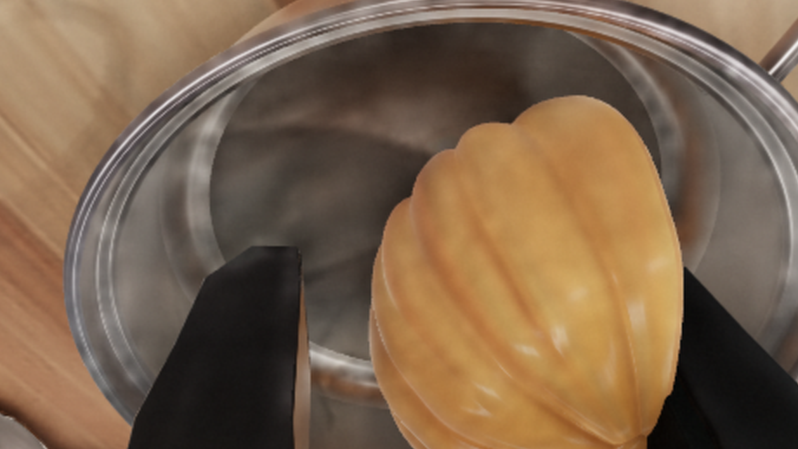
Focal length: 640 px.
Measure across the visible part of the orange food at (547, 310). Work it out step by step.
Physical span ≈ 3.7 cm
Endpoints: (369, 310), (683, 310)
Span in the image = 683 - 369 = 314 px
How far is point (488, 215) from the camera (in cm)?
6.9
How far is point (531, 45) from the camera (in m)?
0.087
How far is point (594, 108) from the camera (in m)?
0.072
